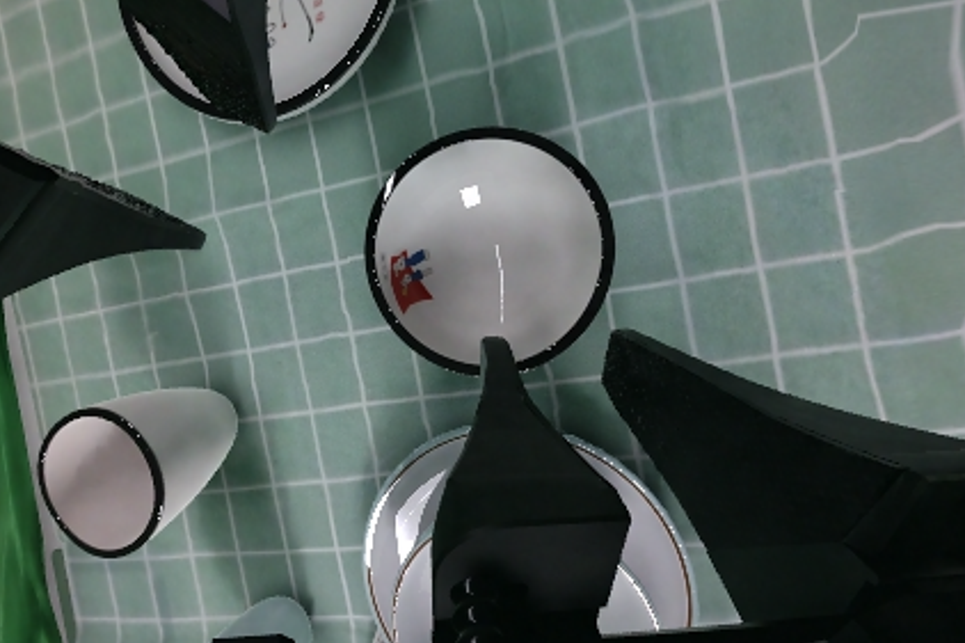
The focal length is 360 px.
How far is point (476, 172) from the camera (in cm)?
18.6
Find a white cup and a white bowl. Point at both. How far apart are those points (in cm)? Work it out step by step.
White cup: at (101, 488), depth: about 20.5 cm
White bowl: at (465, 195), depth: about 19.5 cm
Gap across the image: about 26.7 cm
Depth gap = 20.5 - 19.5 = 1.0 cm
Total distance = sqrt(gap across the image^2 + depth gap^2) = sqrt(26.7^2 + 1.0^2) = 26.7 cm
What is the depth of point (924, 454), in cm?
5.2
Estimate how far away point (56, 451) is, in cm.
18.8
